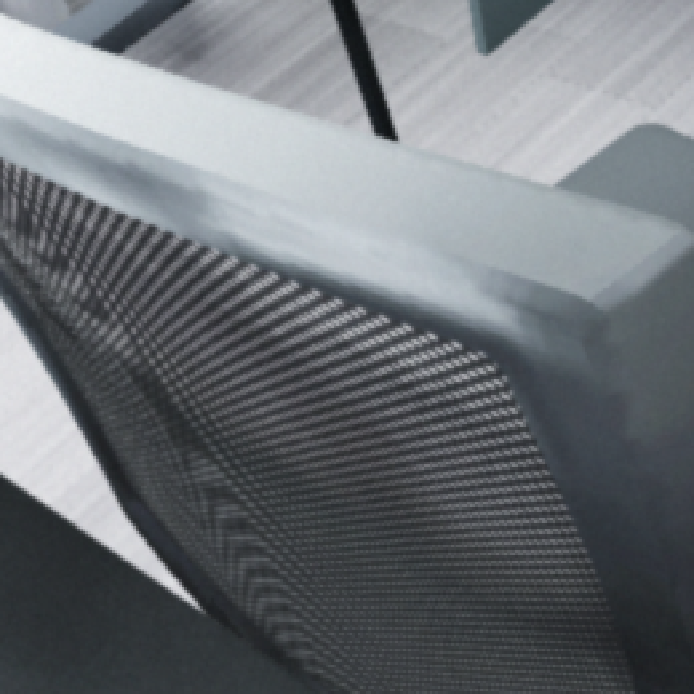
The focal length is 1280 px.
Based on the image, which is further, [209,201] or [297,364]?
[297,364]

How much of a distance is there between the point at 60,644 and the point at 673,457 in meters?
0.21

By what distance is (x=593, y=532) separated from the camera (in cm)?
30.8

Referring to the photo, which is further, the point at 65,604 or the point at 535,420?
the point at 65,604

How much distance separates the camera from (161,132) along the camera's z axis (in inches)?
10.70

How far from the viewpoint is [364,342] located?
1.017 ft

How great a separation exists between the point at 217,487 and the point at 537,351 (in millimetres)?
333

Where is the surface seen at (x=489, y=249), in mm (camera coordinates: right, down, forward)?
(25, -18, 229)

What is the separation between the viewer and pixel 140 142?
273mm

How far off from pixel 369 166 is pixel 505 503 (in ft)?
0.43

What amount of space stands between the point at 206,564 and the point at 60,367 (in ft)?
0.44

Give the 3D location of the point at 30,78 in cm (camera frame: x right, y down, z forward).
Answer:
(-7.5, -6.4, 29.7)

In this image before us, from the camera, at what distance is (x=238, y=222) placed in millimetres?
268

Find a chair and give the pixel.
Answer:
(305, 345)

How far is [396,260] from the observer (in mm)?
240

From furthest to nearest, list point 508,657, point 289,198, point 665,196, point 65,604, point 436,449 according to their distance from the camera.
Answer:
point 665,196, point 508,657, point 65,604, point 436,449, point 289,198

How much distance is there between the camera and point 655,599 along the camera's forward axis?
324mm

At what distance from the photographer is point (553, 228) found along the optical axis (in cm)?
22.9
